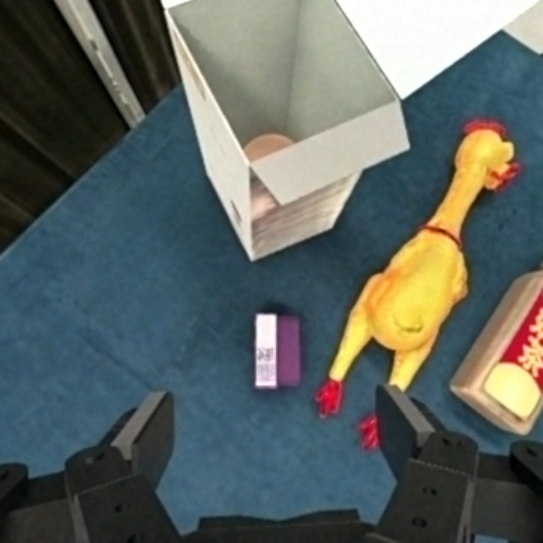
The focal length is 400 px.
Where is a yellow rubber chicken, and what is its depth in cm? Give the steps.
Pixel: (408, 326)
Opposite edges: (392, 259), (457, 300)
Apparent span = sqrt((457 - 392)**2 + (300 - 259)**2) = 77 px
Actual span ~ 6.7 cm
Depth = focal length * actual span / apparent span = 400 * 6.7 / 77 = 34.8 cm
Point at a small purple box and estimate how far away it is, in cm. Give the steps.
Pixel: (282, 335)
Opposite edges: (276, 313), (276, 388)
Apparent span = 388 - 313 = 75 px
Actual span ~ 6.1 cm
Depth = focal length * actual span / apparent span = 400 * 6.1 / 75 = 32.5 cm
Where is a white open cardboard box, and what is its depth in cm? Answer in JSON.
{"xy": [239, 63], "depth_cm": 27.8}
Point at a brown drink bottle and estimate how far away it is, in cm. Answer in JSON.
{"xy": [494, 374], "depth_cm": 33.0}
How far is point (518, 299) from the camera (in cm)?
35.5
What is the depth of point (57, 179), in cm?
71.1
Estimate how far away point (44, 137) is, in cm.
64.0
